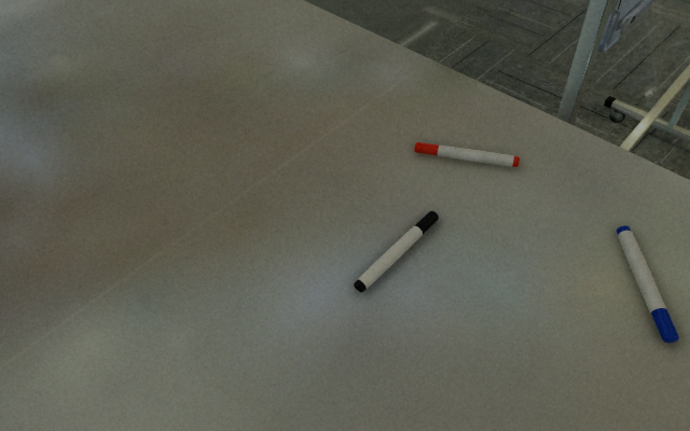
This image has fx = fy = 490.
Query: The blue cap seen at (662, 327): less than 0.2 metres from camera?
Result: Nope.
Query: So how far is the white marker seen at (647, 288) from the blue cap seen at (662, 327), in meters?
Result: 0.031 metres.
Query: I'd like the distance from the camera to the white marker seen at (647, 288). Report lengths in meters.
Result: 0.365 metres.
Query: Estimate the real-world distance between the spot at pixel (631, 260) and the spot at pixel (623, 240). Report lengths in meters.
Result: 0.019 metres.
